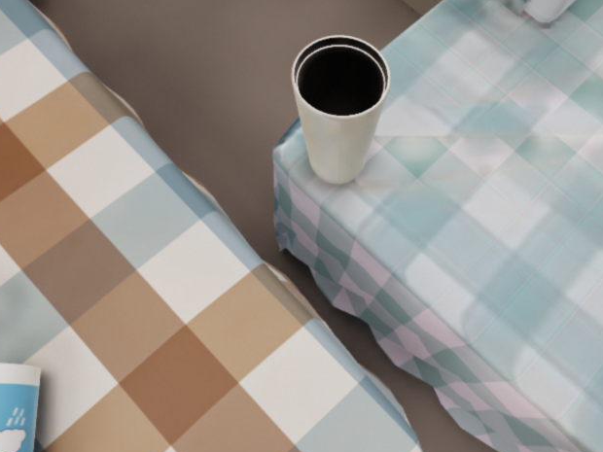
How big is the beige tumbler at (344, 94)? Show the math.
Actual size: about 12.4 cm
Opposite edges: (331, 36), (362, 170)
Size in pixels = sqrt((362 - 331)^2 + (170 - 36)^2) = 138 px
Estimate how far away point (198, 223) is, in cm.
30.8
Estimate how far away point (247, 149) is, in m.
0.816
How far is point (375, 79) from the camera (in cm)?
32.1
